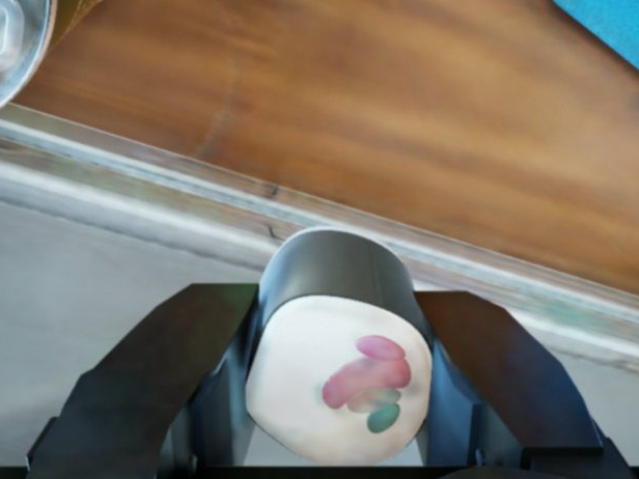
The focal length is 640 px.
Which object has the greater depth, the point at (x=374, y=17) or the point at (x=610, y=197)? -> the point at (x=610, y=197)
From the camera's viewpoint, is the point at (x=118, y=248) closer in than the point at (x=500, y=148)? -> yes
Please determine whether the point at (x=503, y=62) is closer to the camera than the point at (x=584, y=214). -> yes
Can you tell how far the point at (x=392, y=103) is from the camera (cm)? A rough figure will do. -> 21 centimetres
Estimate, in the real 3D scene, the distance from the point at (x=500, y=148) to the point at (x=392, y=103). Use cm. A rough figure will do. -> 4 centimetres
